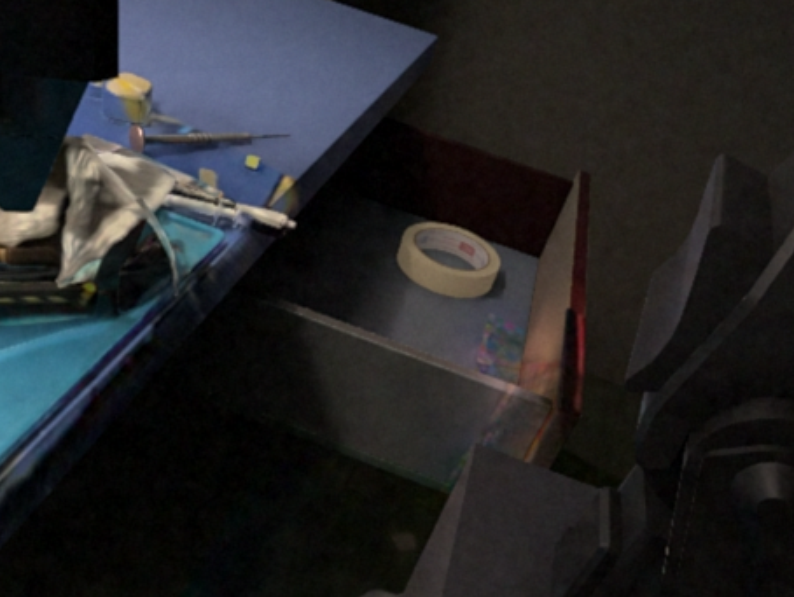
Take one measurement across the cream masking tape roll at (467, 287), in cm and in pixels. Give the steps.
True span: about 9.9 cm
Edges: (402, 242), (494, 279)
Span in pixels = sqrt((494 - 402)^2 + (279 - 242)^2) = 99 px
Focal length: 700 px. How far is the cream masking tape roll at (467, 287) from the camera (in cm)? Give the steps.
Depth = focal length * true span / span in pixels = 700 * 9.9 / 99 = 70.0 cm
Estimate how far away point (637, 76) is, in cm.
134.0
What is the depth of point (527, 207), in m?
0.769
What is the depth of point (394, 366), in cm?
44.9
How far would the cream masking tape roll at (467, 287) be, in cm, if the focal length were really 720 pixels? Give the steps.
Depth = focal length * true span / span in pixels = 720 * 9.9 / 99 = 72.0 cm
